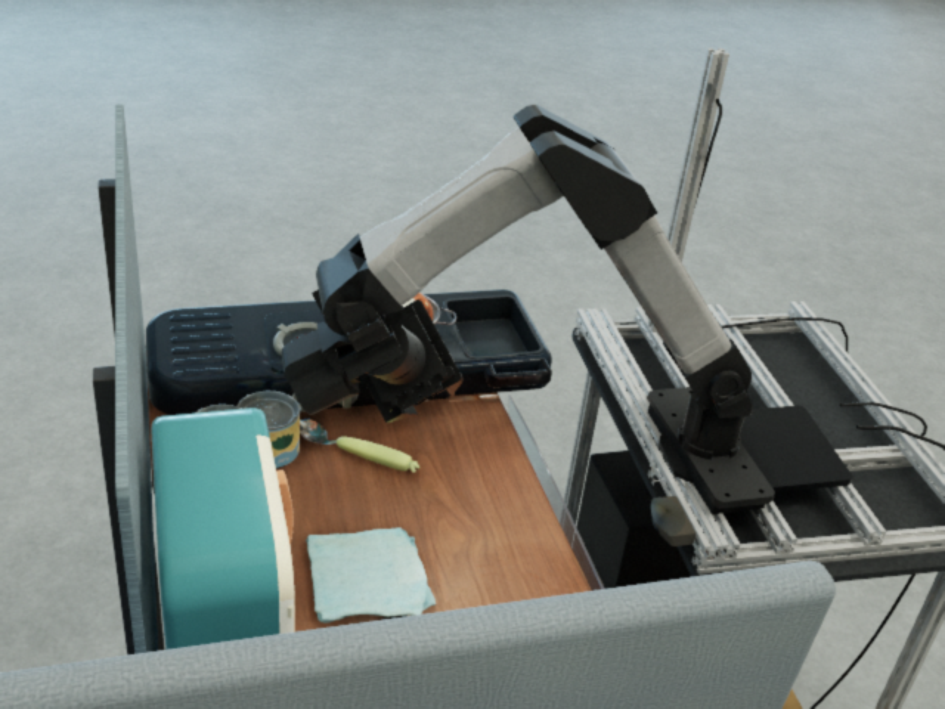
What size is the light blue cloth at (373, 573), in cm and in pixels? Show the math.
True span ≈ 10.5 cm
Endpoints: (313, 579), (423, 569)
Span in the image = √((423 - 313)² + (579 - 569)²) = 110 px
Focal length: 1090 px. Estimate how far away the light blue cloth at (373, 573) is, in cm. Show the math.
Distance = focal length × true span / span in the image = 1090 × 10.5 / 110 = 104.0 cm
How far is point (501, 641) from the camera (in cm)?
72.7
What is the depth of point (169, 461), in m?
0.922
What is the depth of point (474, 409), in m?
1.283
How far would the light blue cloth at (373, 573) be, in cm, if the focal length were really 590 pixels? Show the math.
Distance = focal length × true span / span in the image = 590 × 10.5 / 110 = 56.3 cm
